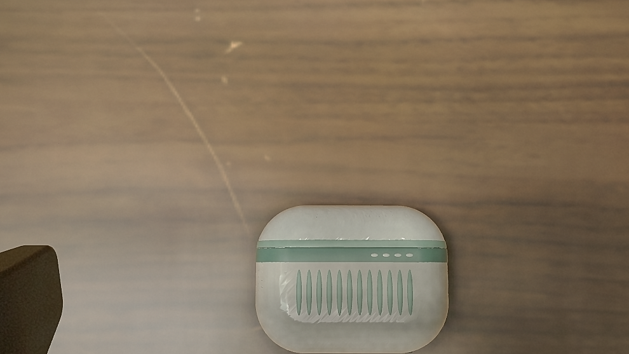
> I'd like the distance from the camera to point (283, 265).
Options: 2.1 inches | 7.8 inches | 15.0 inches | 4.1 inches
7.8 inches
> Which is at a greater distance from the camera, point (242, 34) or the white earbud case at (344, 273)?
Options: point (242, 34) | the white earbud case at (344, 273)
point (242, 34)
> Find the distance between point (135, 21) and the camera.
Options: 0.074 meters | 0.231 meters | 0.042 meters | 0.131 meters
0.231 meters
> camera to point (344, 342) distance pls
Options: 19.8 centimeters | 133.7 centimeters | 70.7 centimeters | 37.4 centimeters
19.8 centimeters
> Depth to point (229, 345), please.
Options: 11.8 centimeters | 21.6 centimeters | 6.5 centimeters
21.6 centimeters
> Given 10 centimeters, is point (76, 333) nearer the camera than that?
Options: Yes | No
No
